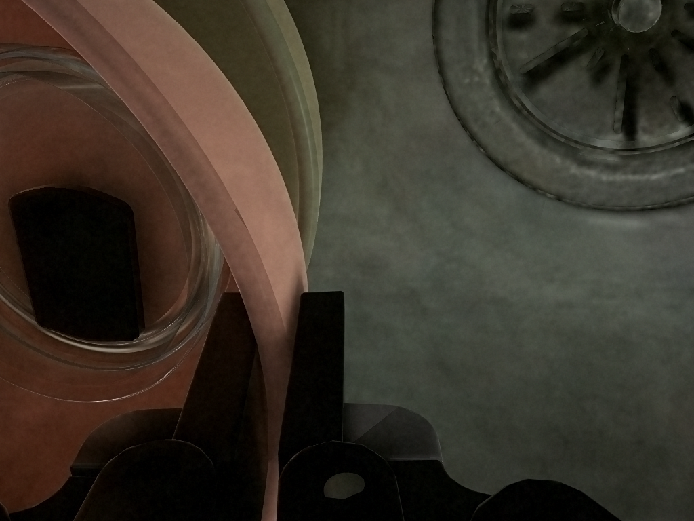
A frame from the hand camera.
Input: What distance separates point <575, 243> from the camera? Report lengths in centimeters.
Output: 21 centimeters
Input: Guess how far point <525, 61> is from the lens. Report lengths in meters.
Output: 0.20 meters
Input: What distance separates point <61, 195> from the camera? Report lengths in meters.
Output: 0.16 meters
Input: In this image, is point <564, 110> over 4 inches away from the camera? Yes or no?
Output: yes
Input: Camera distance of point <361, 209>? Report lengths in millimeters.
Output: 221 millimeters
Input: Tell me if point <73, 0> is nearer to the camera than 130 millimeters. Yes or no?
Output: yes
